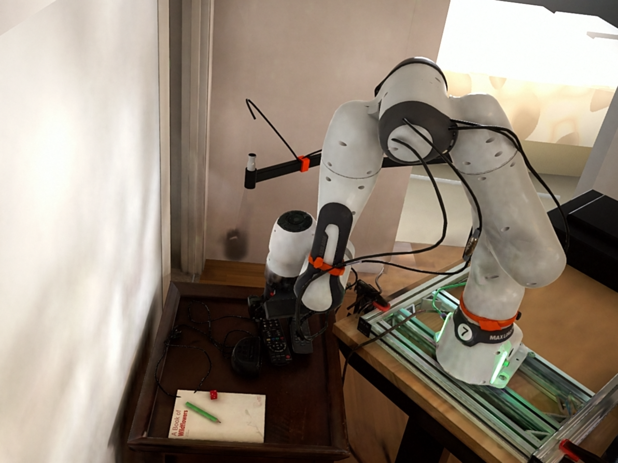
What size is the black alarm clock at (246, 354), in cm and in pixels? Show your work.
Real size ≈ 9.4 cm
Edge pixels: (246, 337), (246, 377)
Size in pixels = 377 − 337 = 40 px
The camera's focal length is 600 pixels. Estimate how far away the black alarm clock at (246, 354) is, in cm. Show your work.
Depth = focal length × real size ÷ size in pixels = 600 × 9.4 ÷ 40 = 141.0 cm
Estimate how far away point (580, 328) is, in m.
1.54
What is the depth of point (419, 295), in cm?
151.0
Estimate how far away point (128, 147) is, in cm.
110.0
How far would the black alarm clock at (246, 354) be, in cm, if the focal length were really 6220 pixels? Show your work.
Depth = focal length × real size ÷ size in pixels = 6220 × 9.4 ÷ 40 = 1461.7 cm
